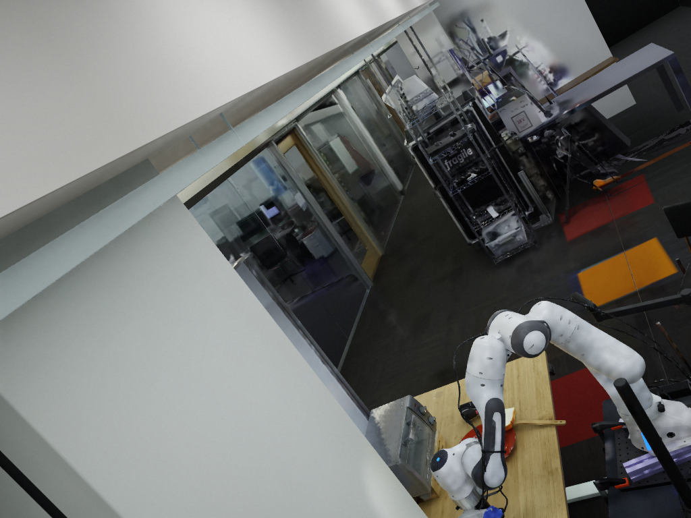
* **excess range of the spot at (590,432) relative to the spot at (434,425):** 0.68 metres
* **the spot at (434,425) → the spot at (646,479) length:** 0.86 metres
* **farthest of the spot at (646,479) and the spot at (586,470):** the spot at (586,470)
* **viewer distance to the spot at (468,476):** 1.72 metres
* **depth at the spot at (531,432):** 2.23 metres
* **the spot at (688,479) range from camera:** 1.74 metres
